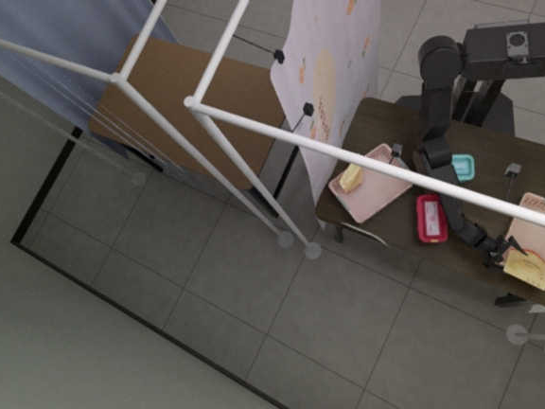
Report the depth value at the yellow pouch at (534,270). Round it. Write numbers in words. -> One hundred fifty-nine centimetres.
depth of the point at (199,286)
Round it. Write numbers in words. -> Two hundred seventy centimetres.
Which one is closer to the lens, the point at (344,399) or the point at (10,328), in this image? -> The point at (10,328).
